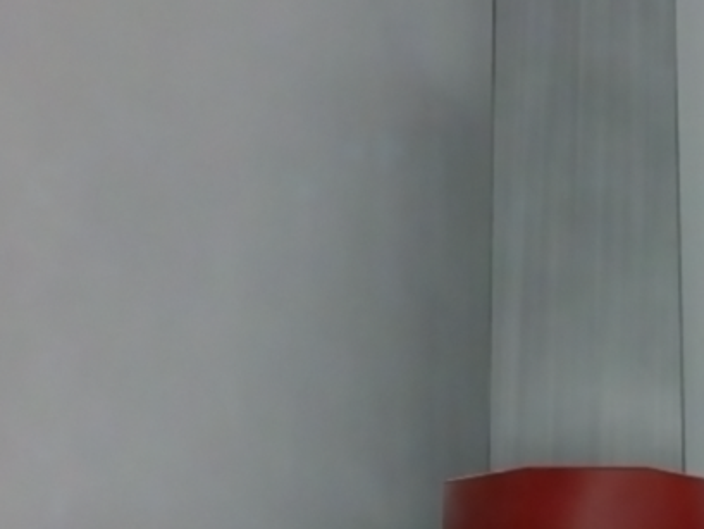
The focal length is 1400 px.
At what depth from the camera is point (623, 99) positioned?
10.4cm

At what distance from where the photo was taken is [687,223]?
148mm

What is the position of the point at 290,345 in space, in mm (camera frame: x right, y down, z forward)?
(-6, 8, 147)

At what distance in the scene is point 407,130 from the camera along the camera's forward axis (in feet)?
0.50

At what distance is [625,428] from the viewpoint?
0.10 meters

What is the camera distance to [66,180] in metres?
0.15

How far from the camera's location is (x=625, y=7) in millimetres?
107

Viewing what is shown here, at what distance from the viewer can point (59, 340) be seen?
148 millimetres

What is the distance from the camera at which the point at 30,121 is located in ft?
0.51

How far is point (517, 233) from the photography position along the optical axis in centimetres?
10.2
